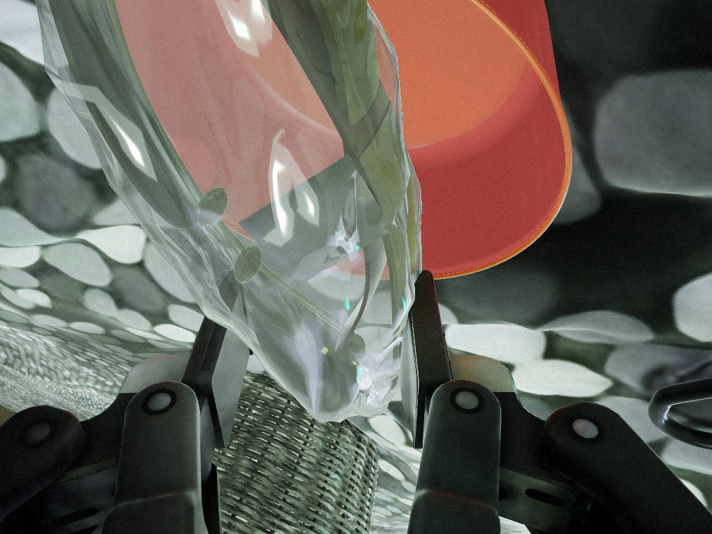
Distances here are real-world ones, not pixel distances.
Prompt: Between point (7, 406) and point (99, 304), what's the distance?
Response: around 97.3 centimeters

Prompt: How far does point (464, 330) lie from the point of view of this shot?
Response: around 24.5 centimeters

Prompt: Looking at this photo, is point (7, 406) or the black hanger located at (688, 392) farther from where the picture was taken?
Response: point (7, 406)

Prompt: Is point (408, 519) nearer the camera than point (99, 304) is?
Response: nope

